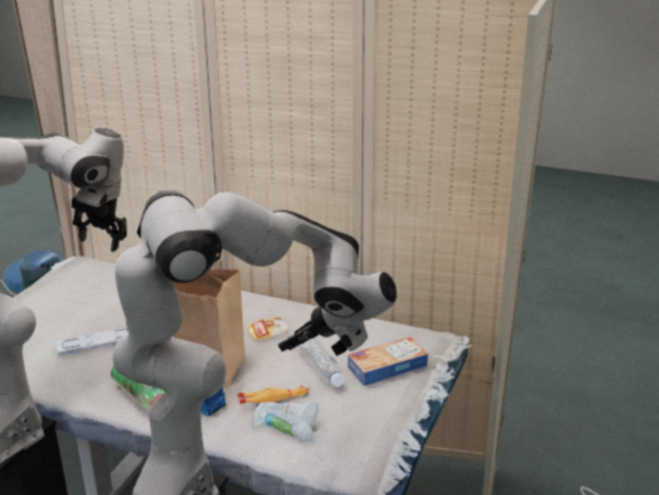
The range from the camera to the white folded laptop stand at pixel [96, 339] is 2.44 metres.
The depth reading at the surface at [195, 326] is 2.20 metres.
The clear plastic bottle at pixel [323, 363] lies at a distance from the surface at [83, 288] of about 0.93 metres.
